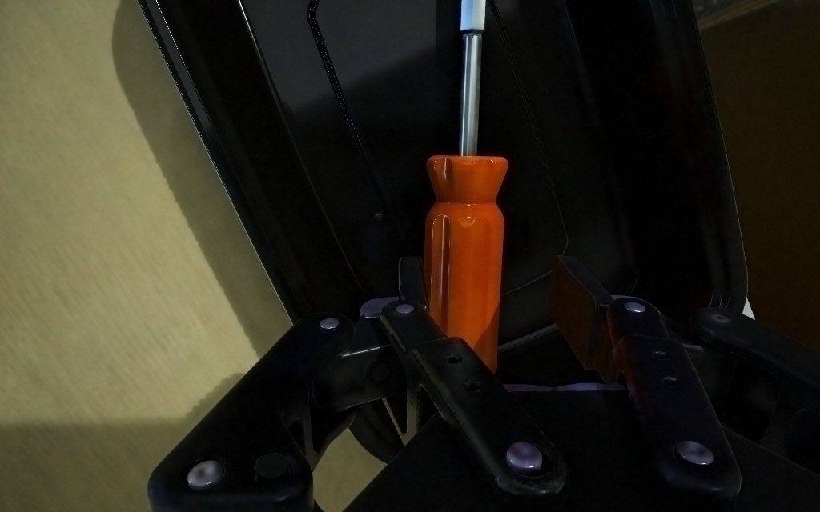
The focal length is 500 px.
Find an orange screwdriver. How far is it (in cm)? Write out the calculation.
Position in the image: (465, 250)
Endpoints: (431, 184), (500, 187)
Span in the image = sqrt((500 - 431)^2 + (187 - 184)^2) = 69 px
Real span: about 2.5 cm
Distance = focal length * real span / span in the image = 500 * 2.5 / 69 = 18.1 cm
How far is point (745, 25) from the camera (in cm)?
33.6
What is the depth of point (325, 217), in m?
0.197
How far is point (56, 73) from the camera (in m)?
0.181
